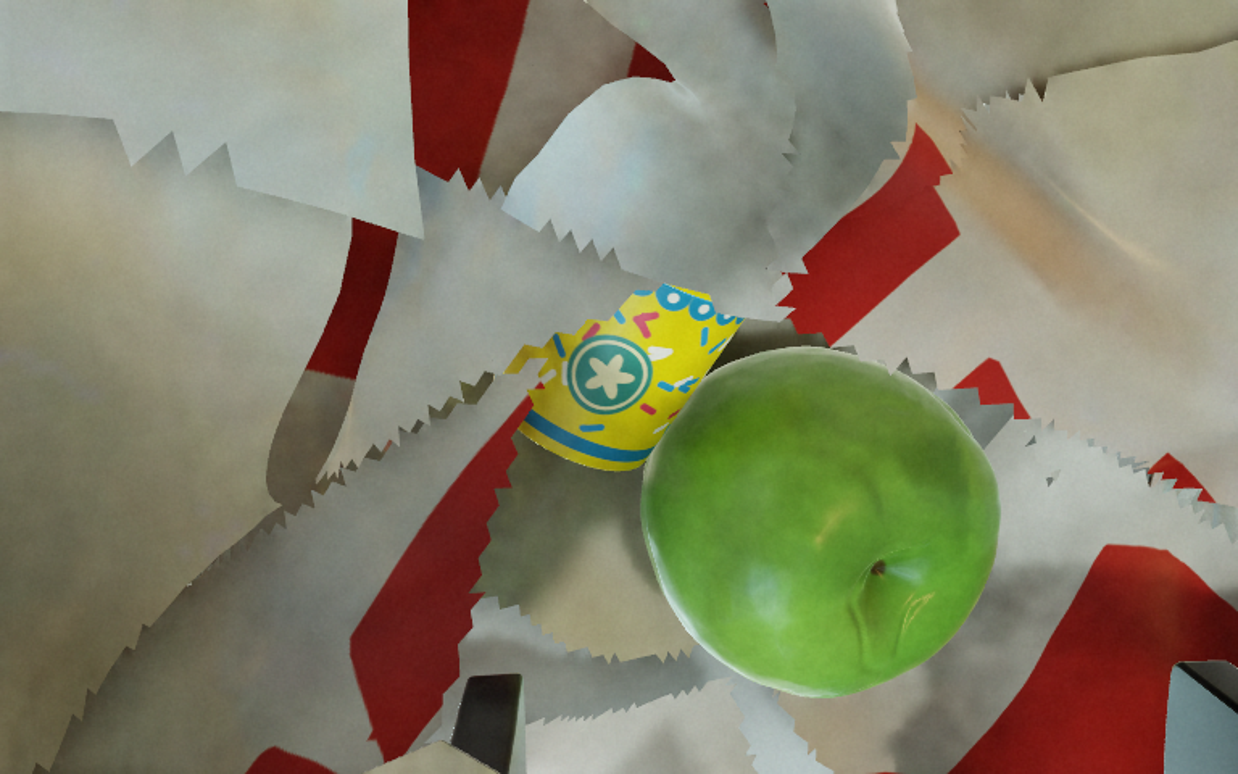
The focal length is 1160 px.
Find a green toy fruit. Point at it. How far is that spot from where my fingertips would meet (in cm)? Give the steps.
Where the fingertips would meet: at (827, 689), depth ≈ 16.5 cm
Green toy fruit: at (850, 558), depth ≈ 22.9 cm
Forward = object depth - fingertip depth = 22.9 - 16.5 = 6.4 cm
Right of the fingertips ≈ 1.6 cm
Down from the fingertips ≈ -0.9 cm
Total distance = sqrt(forward^2 + right^2 + down^2) = sqrt(6.4^2 + 1.6^2 + (-0.9)^2) = 6.7 cm
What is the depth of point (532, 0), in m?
0.230
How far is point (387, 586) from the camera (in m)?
0.179
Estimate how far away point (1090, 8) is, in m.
0.181
